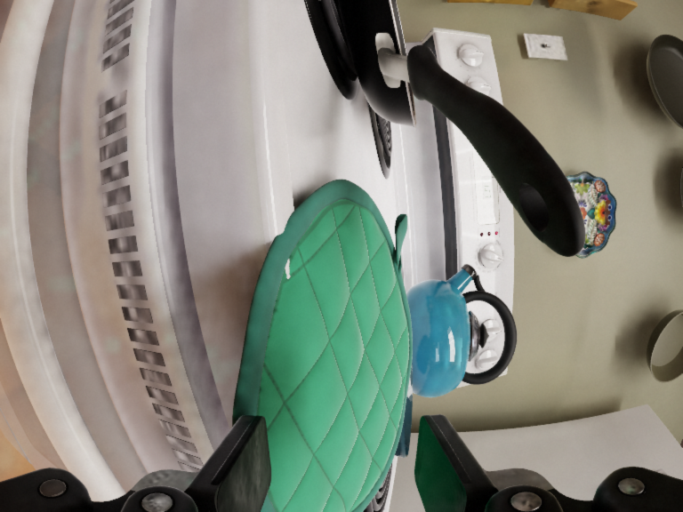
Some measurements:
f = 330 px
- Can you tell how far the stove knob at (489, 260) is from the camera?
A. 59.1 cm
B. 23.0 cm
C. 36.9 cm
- A.
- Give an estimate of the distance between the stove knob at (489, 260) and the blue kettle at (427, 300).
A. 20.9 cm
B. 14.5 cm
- A.
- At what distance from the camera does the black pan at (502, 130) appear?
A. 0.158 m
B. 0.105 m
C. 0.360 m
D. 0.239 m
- B.
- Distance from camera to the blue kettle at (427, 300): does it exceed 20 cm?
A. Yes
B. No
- A.
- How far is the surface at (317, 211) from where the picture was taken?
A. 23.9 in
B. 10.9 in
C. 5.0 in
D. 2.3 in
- C.
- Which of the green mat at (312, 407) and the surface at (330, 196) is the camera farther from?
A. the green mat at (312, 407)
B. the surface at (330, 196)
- B.
